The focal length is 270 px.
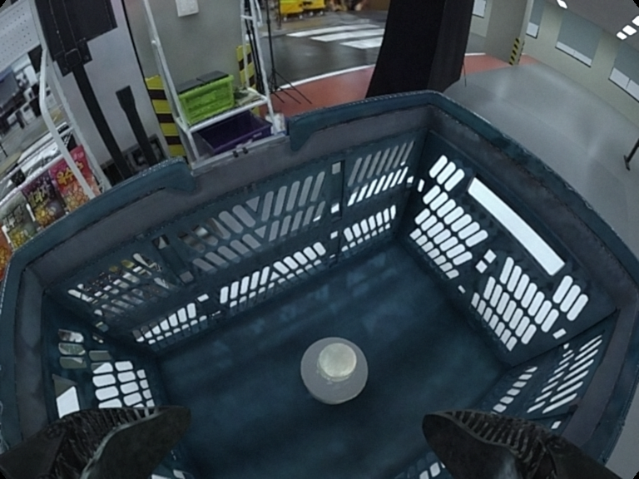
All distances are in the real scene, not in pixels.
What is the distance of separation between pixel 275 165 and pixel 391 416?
0.303 meters

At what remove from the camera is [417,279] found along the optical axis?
386 mm

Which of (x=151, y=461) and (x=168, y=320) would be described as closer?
(x=151, y=461)

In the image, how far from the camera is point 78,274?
15.9 centimetres

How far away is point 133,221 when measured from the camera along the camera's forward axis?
17.0cm

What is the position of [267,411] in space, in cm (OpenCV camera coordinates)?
(-6.2, 20.4, 27.5)

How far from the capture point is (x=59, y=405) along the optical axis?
0.763ft

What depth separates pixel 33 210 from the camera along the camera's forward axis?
0.593 metres

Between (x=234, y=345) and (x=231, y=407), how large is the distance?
0.082 meters

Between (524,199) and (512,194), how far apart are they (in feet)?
0.045

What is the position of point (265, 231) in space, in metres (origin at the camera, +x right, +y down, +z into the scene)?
(-0.051, -0.008, 0.256)

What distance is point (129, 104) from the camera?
2.898 feet

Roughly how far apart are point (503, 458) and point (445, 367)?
0.995 feet

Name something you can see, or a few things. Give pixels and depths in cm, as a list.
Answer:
- green crate (210,96): 129.0 cm
- dark teal basket (225,387): 29.0 cm

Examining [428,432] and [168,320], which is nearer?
[428,432]

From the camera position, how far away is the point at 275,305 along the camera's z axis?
1.187ft

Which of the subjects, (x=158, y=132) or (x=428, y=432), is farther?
(x=158, y=132)

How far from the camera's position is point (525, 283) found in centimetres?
38.0
